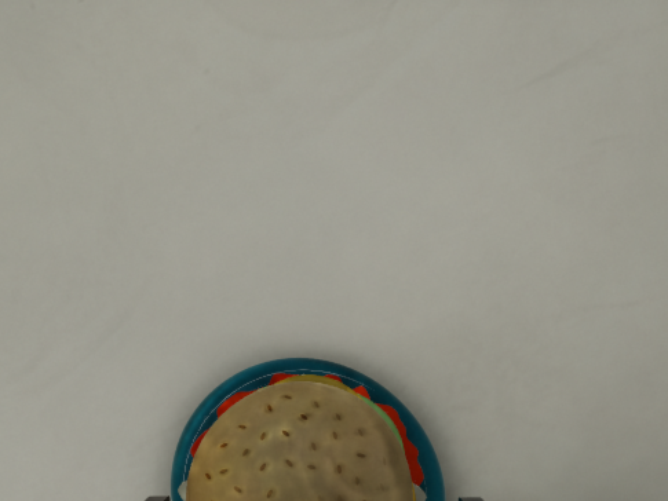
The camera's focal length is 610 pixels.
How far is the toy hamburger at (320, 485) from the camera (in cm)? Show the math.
Real size: about 6.9 cm
Edges: (181, 483), (419, 488)
Size in the image = sqrt((419 - 181)^2 + (488 - 483)^2) = 238 px
Distance = focal length * real size / size in the image = 610 * 6.9 / 238 = 17.7 cm
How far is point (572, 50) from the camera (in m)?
0.267
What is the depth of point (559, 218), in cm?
25.3
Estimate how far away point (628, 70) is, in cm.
26.5
